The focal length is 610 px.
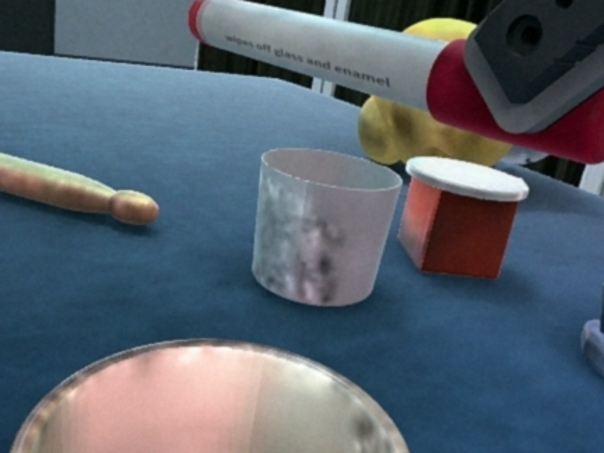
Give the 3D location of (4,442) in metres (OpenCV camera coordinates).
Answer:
(-0.066, 0.048, 0.137)

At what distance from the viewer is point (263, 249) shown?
0.224 m

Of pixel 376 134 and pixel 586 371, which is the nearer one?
pixel 586 371

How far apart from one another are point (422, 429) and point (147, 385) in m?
0.084

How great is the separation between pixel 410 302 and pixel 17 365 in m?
0.140

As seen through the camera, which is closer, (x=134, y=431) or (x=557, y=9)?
(x=557, y=9)

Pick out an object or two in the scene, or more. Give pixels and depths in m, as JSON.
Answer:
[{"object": "white round container", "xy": [330, 262], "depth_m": 0.214}, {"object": "red white marker", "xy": [401, 56], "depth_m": 0.136}]

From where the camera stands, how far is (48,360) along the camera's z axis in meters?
0.168

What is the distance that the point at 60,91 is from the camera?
52.0 centimetres

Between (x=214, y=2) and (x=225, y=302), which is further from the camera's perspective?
(x=225, y=302)

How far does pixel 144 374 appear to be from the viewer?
4.36 inches

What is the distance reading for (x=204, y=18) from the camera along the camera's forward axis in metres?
0.195

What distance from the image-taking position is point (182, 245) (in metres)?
0.256

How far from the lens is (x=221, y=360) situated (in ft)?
0.382

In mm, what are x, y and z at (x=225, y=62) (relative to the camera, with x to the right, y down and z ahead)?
(-163, -354, 1324)

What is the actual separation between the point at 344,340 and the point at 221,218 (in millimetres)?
113

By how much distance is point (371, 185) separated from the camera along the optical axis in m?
0.248

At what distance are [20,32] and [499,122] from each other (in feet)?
4.138
